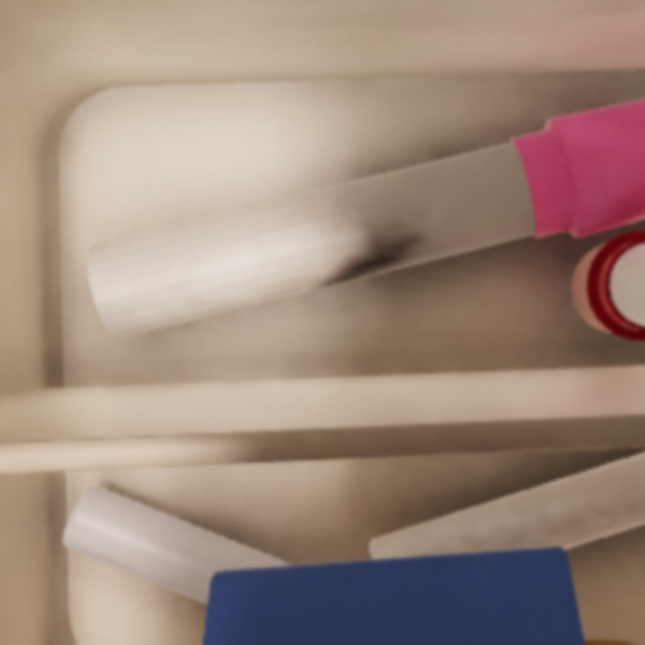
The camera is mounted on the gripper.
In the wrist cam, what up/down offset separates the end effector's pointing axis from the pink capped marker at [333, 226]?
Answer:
1.3 centimetres up
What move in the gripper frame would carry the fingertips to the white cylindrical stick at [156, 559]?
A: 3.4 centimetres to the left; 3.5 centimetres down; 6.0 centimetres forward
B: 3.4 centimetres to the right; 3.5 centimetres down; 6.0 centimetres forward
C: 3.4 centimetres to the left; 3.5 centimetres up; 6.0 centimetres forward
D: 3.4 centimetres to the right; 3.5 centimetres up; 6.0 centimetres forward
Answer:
A: 3.4 centimetres to the left; 3.5 centimetres down; 6.0 centimetres forward
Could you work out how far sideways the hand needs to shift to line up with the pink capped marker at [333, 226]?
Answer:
0.6 centimetres to the left
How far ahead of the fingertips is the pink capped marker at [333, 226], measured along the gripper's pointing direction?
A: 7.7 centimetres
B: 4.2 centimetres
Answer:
A: 7.7 centimetres
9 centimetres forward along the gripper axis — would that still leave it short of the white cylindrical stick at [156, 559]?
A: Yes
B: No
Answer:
B: No
